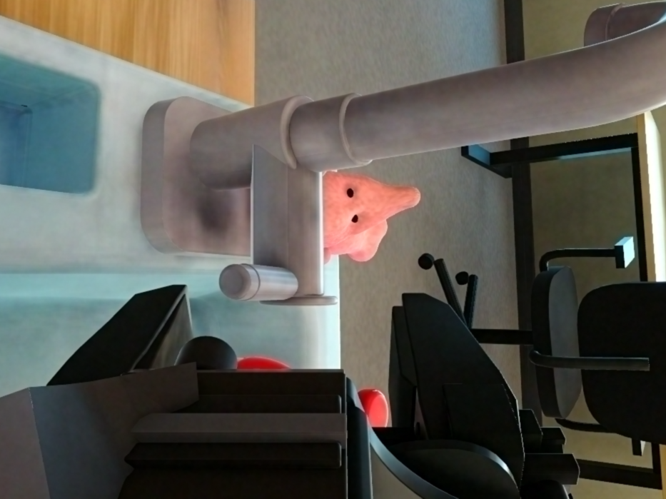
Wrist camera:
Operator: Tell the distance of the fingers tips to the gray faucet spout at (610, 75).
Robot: Around 9.4 centimetres, I'd say.
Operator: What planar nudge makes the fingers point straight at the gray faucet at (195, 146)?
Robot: 3.6 centimetres left and 2.6 centimetres up should do it.
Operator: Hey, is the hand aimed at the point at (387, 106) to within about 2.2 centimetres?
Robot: No
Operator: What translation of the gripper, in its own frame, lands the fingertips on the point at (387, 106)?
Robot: In the tool frame, the offset from the fingertips to the point at (387, 106) is 2.5 centimetres right, 4.6 centimetres up and 4.1 centimetres forward.
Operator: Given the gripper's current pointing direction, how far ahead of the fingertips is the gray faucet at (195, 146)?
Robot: The gray faucet at (195, 146) is 7.0 centimetres ahead.
